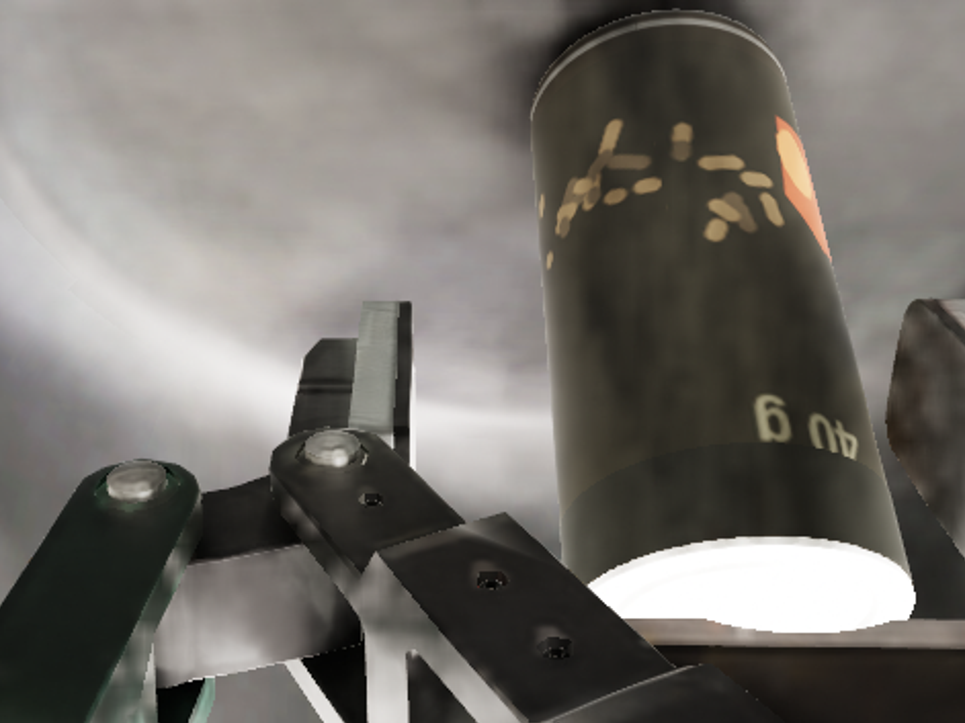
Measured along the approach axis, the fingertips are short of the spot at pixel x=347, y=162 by 5.6 centimeters.
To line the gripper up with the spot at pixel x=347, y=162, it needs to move 4.3 centimeters to the left.
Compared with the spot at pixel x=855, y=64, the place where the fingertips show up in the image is lower.
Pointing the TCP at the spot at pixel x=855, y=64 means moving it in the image up.
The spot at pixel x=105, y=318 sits 11.5 centimeters from the gripper's fingertips.
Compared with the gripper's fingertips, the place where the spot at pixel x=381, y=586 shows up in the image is lower.
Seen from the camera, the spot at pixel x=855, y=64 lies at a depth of 19.7 centimeters.
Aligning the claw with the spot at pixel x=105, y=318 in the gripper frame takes 9.1 centimeters to the left and 2.7 centimeters down.
